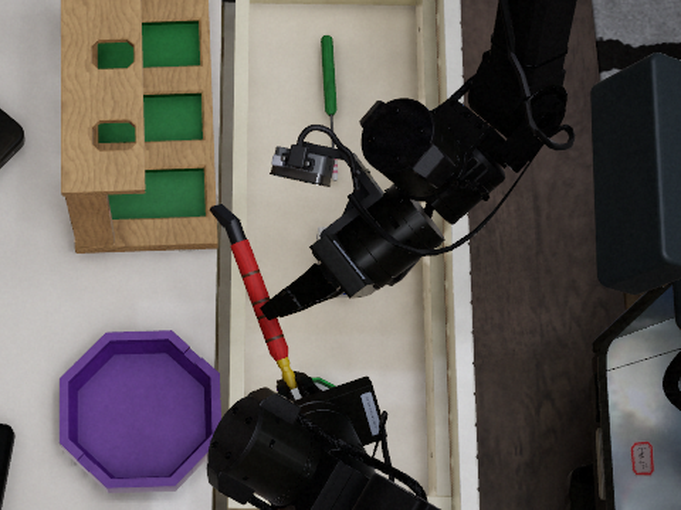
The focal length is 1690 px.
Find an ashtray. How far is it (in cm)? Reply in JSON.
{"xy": [129, 412], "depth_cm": 146.4}
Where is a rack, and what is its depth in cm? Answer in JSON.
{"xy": [139, 128], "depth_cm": 141.1}
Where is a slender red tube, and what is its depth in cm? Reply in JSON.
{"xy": [229, 220], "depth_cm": 133.0}
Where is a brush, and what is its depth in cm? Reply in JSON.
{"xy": [331, 98], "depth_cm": 169.4}
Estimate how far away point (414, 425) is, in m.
1.586
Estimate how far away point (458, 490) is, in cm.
145.8
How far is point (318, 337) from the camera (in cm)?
161.7
